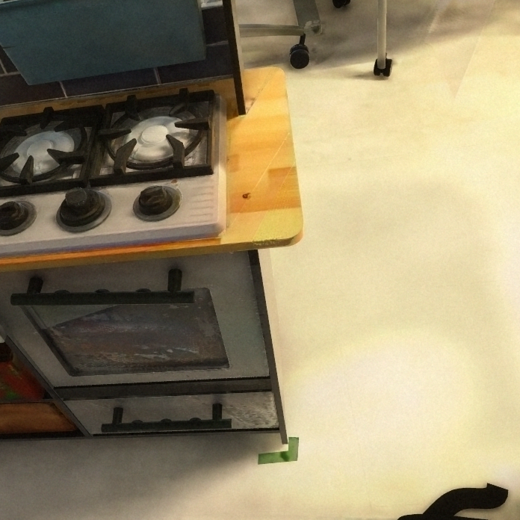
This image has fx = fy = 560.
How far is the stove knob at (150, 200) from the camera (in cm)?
57.6
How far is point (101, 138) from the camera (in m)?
0.641
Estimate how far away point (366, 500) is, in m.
0.891
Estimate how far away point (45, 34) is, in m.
0.648
